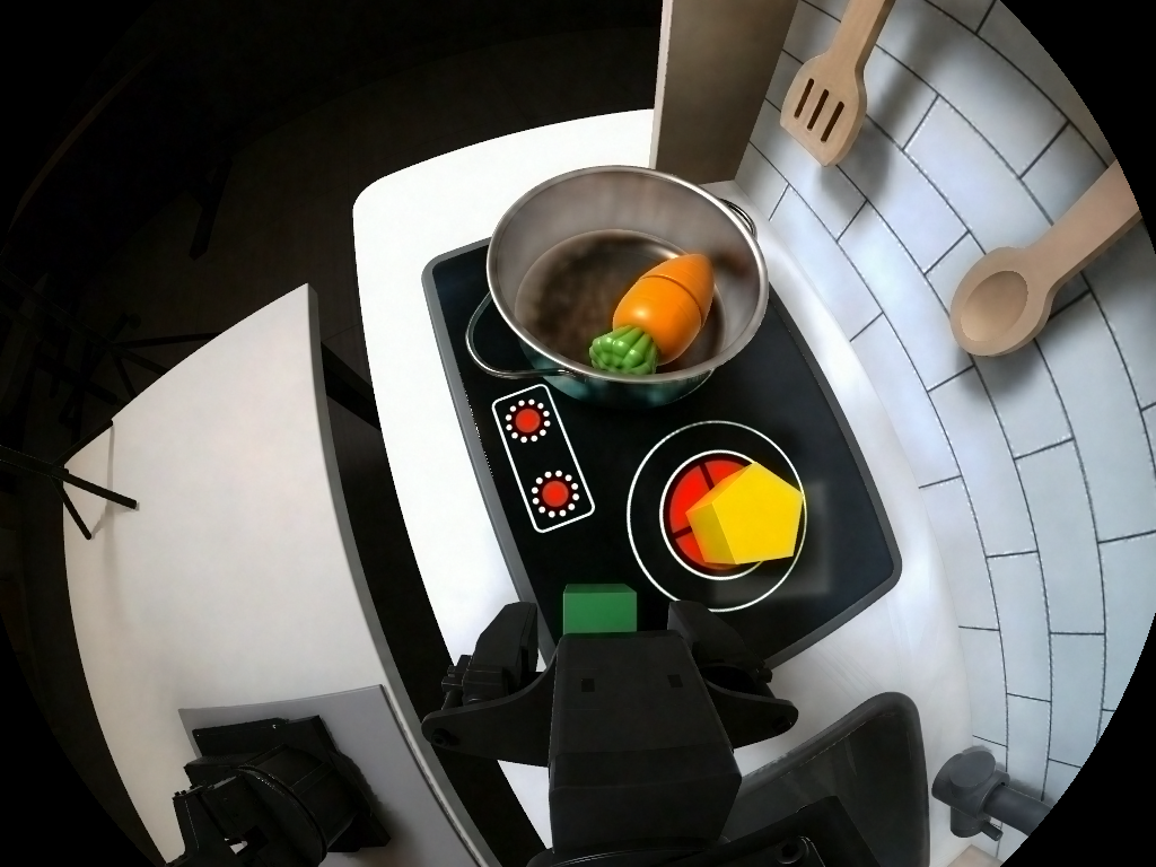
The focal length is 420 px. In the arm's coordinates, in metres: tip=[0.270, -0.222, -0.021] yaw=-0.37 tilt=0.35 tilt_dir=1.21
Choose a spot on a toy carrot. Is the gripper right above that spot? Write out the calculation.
Toy carrot: pixel (700, 289)
Going straight down, the gripper lands at: (600, 618)
Gap right in the image ≈ 0.046 m
Gap up in the image ≈ 0.141 m
Image right, in the arm's axes = (cos(yaw), sin(yaw)) = (cos(-0.37), sin(-0.37)) = (0.932, -0.362)
Image up, in the arm's axes = (-sin(yaw), cos(yaw)) = (0.362, 0.932)
Move = gap right · image right + gap up · image up = 0.046 · (0.932, -0.362) + 0.141 · (0.362, 0.932) = (0.094, 0.115) m
Goal = tip + move = (0.270, -0.222) + (0.094, 0.115) = (0.364, -0.107) m
Length of the move = √(0.094² + 0.115²) = 0.149 m
Lined up (within 0.02 m)? 0.149 ≥ 0.02, so no
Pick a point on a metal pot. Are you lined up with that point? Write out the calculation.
Metal pot: pixel (594, 216)
Going straight down, the gripper lands at: (600, 618)
Gap right in the image ≈ 0.000 m
Gap up in the image ≈ 0.203 m
Image right, in the arm's axes = (cos(yaw), sin(yaw)) = (cos(-0.37), sin(-0.37)) = (0.932, -0.362)
Image up, in the arm's axes = (-sin(yaw), cos(yaw)) = (0.362, 0.932)
Move = gap right · image right + gap up · image up = 0.000 · (0.932, -0.362) + 0.203 · (0.362, 0.932) = (0.073, 0.189) m
Goal = tip + move = (0.270, -0.222) + (0.073, 0.189) = (0.343, -0.033) m
Length of the move = √(0.073² + 0.189²) = 0.203 m
Lined up (within 0.02 m)? 0.203 ≥ 0.02, so no
